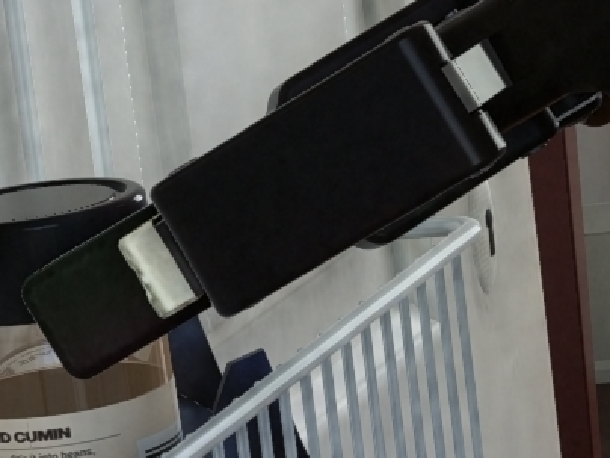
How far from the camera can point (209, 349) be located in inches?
37.88

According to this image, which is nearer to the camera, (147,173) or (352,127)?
(352,127)

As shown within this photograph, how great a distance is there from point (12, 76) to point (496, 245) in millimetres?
373

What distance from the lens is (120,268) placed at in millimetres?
780

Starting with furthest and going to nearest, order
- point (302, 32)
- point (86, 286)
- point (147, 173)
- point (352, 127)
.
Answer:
point (302, 32) → point (147, 173) → point (86, 286) → point (352, 127)

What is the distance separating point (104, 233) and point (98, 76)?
228 mm

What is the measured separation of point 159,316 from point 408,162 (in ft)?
0.214

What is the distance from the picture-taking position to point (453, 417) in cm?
95.5

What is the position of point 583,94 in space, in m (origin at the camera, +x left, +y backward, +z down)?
(-0.053, -0.801, -0.025)

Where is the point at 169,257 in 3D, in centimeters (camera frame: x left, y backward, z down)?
(2.4, -76.2, 0.5)

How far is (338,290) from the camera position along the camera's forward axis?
1262 mm

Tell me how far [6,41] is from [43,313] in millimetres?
242

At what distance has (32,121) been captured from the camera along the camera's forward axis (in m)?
1.021

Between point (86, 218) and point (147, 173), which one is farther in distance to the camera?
point (147, 173)

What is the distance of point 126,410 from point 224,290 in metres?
0.080

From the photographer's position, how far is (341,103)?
731 mm

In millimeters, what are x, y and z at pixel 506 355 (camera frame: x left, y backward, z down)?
(-66, -1383, 41)

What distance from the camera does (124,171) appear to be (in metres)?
1.087

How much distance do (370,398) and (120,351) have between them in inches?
5.08

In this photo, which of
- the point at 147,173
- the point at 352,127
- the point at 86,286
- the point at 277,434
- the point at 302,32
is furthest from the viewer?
the point at 302,32

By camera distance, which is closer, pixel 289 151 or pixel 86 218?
pixel 289 151

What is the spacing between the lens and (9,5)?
1015mm

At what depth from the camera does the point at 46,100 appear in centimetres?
104.2
